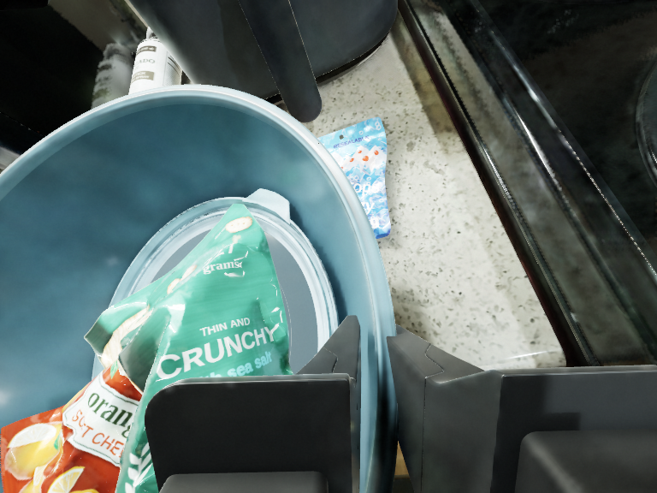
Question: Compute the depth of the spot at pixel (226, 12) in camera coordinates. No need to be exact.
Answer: approx. 22 centimetres

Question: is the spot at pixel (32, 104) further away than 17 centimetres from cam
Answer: yep

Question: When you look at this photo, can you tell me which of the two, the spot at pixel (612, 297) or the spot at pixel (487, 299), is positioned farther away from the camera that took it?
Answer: the spot at pixel (487, 299)

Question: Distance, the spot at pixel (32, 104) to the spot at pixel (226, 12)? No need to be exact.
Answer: approx. 19 centimetres

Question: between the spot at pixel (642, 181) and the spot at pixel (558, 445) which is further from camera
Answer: the spot at pixel (642, 181)

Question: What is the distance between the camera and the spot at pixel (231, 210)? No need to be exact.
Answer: approx. 21 centimetres

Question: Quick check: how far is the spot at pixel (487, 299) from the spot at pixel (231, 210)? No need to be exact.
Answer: approx. 21 centimetres

